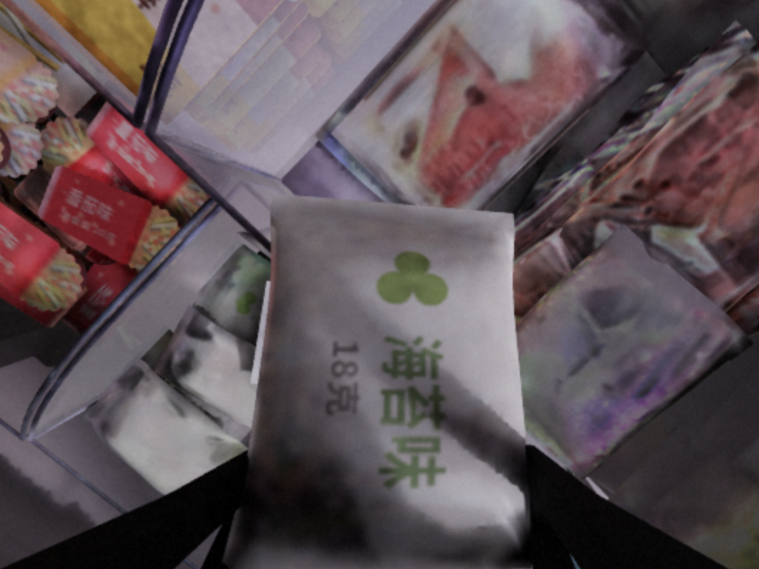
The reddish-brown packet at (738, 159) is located 0.23m from the end effector's fingertips.
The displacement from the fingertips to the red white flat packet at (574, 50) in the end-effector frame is 0.10m to the right, 0.13m up and 0.21m forward.
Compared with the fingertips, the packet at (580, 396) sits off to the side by 0.10m to the right.
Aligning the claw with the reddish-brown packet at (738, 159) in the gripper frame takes 0.17m to the right and 0.07m up.
